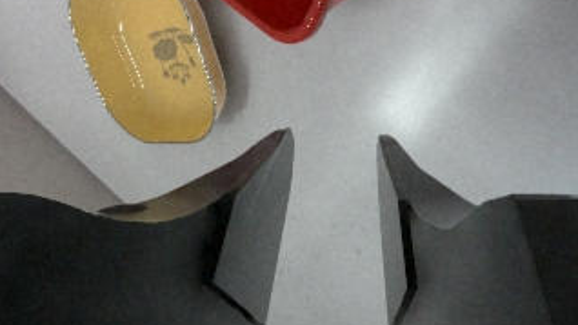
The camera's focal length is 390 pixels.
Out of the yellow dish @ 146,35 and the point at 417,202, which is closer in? The point at 417,202
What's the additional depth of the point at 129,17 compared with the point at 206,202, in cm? 28.3 cm
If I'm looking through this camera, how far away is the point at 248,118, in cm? 34.3 cm
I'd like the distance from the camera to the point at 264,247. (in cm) 11.3 cm
